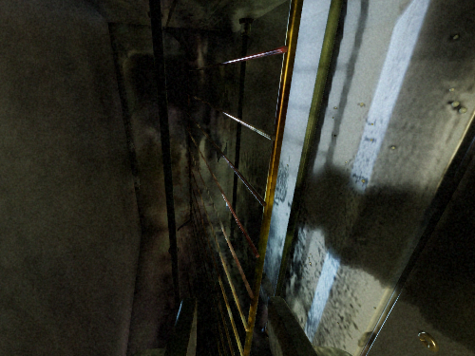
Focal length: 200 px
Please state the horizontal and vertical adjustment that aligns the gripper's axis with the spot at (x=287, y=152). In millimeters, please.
59 millimeters right and 93 millimeters up.
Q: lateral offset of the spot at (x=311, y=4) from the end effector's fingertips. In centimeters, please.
5.8 centimeters right.
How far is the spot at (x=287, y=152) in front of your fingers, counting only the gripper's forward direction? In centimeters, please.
9.0 centimeters.
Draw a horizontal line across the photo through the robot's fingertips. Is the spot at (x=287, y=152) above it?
Yes.
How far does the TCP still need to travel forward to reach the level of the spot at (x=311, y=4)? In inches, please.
1.1 inches.
